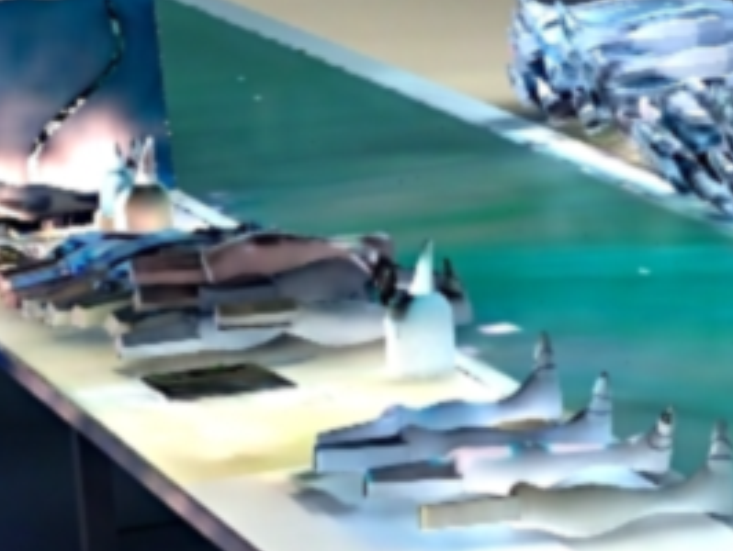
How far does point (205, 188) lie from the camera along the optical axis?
5.115 m

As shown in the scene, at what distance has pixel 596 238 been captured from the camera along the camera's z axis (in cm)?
465.5

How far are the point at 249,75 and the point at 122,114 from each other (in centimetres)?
92.0

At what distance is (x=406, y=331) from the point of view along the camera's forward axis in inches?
159.92

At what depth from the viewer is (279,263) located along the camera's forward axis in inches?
168.09

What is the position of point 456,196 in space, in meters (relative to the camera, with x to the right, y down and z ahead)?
(0.099, -0.087, 4.944)

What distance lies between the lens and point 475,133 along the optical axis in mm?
5333

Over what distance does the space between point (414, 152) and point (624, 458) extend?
163.5 centimetres

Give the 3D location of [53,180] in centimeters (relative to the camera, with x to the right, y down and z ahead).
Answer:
(-35.0, -10.6, 498.5)

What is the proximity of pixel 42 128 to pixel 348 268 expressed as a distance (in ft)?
2.536

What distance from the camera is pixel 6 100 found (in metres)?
4.954

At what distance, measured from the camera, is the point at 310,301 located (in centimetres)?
433.4

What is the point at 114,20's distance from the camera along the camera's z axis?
16.268 ft

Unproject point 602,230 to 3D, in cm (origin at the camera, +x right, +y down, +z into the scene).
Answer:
(24.8, -4.8, 469.6)

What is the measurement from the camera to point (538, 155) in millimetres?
5155
